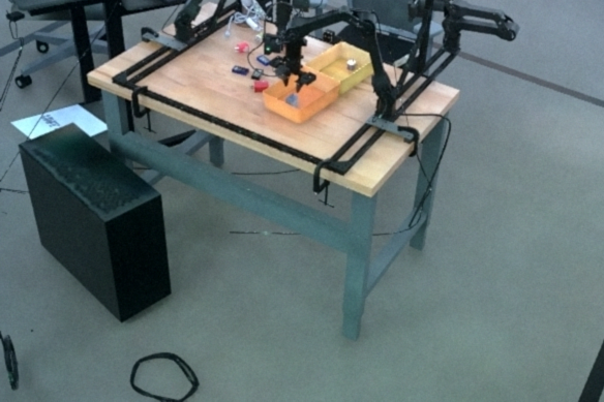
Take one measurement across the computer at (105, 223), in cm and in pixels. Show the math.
True span: about 80.4 cm
Endpoints: (23, 142), (171, 289)
Span in the image = sqrt((171 - 23)^2 + (289 - 142)^2) = 209 px
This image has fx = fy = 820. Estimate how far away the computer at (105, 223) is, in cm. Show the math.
Depth = focal length * true span / span in the image = 820 * 80.4 / 209 = 315.4 cm
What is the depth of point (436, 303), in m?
3.494
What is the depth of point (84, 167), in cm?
308.5
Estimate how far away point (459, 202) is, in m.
4.033
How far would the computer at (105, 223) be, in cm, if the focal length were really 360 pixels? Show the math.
Depth = focal length * true span / span in the image = 360 * 80.4 / 209 = 138.5 cm
